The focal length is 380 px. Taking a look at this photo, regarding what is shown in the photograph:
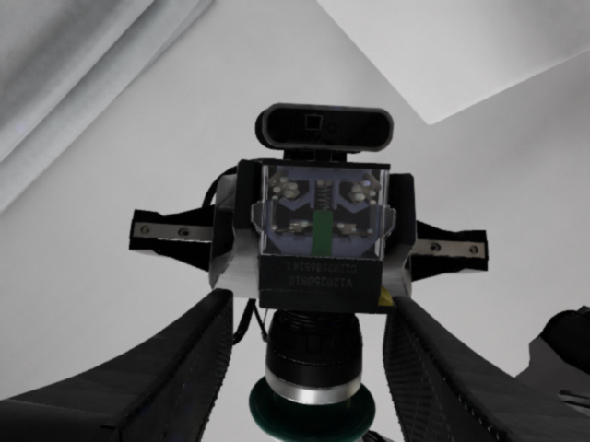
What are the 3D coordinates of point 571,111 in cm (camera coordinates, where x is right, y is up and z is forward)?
(54.8, 21.7, 75.1)

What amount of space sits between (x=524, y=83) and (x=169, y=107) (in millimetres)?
704

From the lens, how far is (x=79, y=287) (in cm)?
78.5

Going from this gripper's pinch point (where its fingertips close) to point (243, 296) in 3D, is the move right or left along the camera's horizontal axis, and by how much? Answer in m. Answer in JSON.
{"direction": "left", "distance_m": 0.026}

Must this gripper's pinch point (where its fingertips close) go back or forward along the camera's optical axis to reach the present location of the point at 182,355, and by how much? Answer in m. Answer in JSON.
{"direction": "back", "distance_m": 0.042}

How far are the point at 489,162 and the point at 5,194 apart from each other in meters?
0.92

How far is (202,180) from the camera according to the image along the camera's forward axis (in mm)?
765

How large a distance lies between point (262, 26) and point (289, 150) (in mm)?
615

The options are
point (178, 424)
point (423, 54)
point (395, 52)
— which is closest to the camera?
point (178, 424)

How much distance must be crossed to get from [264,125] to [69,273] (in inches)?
29.24

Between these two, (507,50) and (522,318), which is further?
(522,318)

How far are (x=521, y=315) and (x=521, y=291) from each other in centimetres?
5.1

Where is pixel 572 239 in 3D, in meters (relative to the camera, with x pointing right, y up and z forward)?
(0.568, -0.039, 0.772)

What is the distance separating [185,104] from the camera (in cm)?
75.3

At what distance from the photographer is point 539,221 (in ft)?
2.52

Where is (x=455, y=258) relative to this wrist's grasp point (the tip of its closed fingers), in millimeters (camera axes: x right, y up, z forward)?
(71, 13, 57)

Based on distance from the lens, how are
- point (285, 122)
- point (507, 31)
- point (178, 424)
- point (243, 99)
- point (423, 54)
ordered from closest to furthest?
1. point (178, 424)
2. point (285, 122)
3. point (507, 31)
4. point (423, 54)
5. point (243, 99)

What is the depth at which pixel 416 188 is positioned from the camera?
765 millimetres

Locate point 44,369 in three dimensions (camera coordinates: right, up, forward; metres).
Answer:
(-0.530, -0.315, 0.800)

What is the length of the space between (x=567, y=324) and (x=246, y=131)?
600 mm

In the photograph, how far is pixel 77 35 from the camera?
0.51 metres

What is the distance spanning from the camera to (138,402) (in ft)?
0.19

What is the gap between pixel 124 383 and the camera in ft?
0.21

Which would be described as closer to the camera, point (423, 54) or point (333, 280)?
point (333, 280)

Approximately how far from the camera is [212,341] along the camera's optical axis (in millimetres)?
98

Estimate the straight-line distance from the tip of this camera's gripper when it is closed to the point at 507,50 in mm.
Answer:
434
